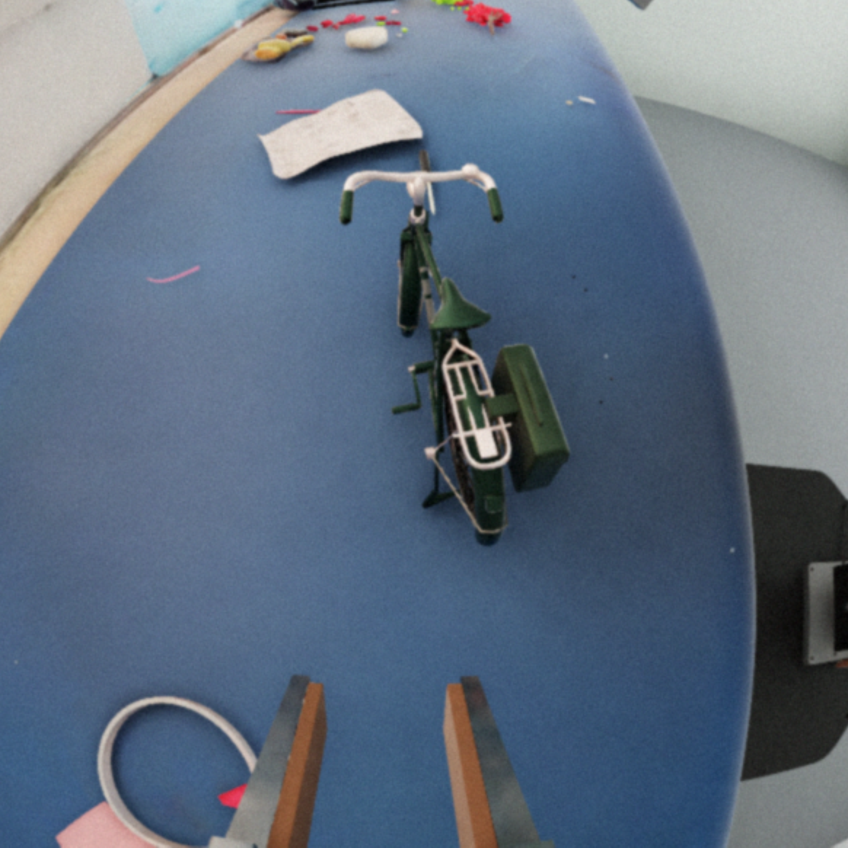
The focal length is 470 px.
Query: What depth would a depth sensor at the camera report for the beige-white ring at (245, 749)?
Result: 14.6 cm
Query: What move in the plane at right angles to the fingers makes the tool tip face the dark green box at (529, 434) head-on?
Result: 4.3 cm right; 5.3 cm up
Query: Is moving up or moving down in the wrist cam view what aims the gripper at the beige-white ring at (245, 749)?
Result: Down
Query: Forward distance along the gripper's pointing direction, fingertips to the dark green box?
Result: 5.2 cm
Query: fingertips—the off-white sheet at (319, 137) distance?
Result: 41.4 cm
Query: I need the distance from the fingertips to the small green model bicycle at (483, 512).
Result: 7.4 cm
